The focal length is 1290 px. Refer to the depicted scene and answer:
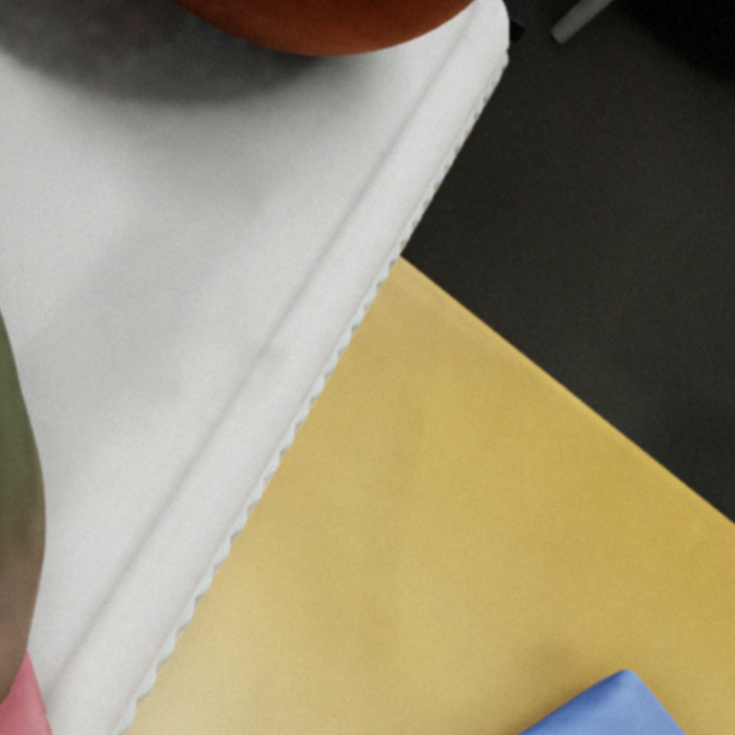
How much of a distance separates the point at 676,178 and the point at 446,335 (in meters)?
1.468

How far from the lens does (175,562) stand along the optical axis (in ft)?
0.581

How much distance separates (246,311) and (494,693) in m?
0.214

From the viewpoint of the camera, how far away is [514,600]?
1.330 ft

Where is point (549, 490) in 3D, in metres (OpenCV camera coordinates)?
(0.062, 0.042, 0.437)

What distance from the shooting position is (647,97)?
191.6 centimetres

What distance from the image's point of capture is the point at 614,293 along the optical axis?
1659 millimetres

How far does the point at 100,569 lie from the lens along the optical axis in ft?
0.567

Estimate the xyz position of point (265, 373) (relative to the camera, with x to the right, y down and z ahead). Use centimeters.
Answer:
(-1.6, 0.1, 20.1)

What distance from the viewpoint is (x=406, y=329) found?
0.448 m

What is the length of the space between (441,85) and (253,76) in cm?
3.9

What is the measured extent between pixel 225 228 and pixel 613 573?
0.255 metres

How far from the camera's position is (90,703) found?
0.527 ft

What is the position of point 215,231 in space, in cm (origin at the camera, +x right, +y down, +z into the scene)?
(-2.5, -2.2, 21.5)

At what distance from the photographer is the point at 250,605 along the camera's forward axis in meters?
0.364

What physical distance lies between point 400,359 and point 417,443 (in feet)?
0.106

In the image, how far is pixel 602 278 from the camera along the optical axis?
5.460 feet

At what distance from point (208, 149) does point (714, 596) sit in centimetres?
28.8
